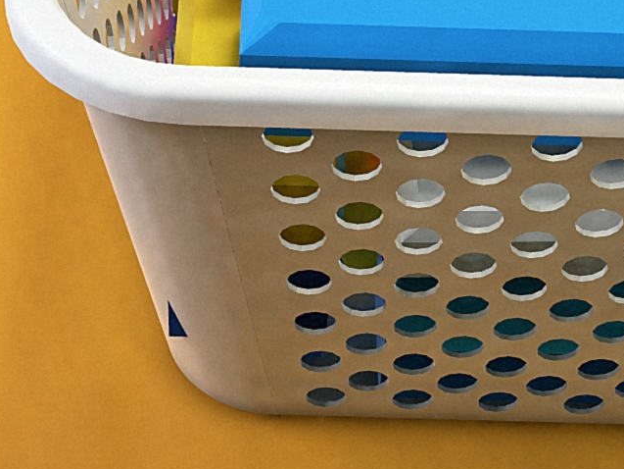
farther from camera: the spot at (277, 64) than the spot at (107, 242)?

no

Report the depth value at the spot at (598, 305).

Its depth is about 315mm.

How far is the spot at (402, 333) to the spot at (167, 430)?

That's roughly 58mm.

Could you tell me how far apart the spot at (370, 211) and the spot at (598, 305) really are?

62mm or so.

